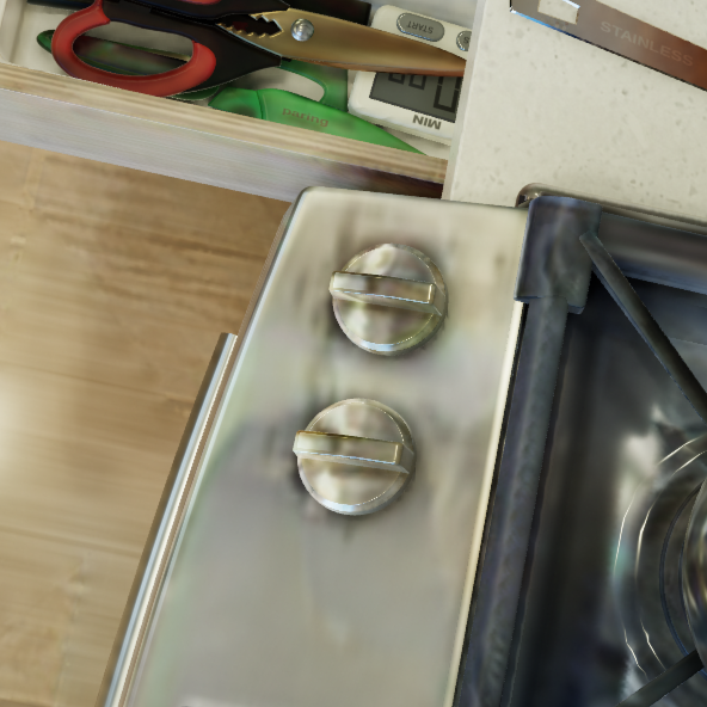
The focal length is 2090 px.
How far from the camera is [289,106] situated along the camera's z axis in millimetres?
1067

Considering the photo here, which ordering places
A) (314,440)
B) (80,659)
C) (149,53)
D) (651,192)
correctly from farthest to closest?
(80,659) → (149,53) → (651,192) → (314,440)

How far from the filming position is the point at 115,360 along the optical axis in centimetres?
180.5

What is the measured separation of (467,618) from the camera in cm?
86.2

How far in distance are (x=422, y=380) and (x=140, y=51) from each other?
0.28 m

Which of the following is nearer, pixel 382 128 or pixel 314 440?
pixel 314 440

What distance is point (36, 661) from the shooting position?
176.2 cm

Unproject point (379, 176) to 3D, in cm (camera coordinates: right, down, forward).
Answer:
(1.2, -8.5, 100.0)

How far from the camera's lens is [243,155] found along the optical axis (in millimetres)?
1010

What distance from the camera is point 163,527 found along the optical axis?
1.02m

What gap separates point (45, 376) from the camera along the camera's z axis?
70.70 inches

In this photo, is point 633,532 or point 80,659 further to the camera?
point 80,659

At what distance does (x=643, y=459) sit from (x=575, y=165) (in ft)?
0.44

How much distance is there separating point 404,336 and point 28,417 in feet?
3.15

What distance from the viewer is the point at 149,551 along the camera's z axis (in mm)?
1018

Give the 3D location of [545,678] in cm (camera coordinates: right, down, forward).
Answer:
(8.2, 13.8, 89.4)

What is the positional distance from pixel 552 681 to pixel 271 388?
6.81 inches
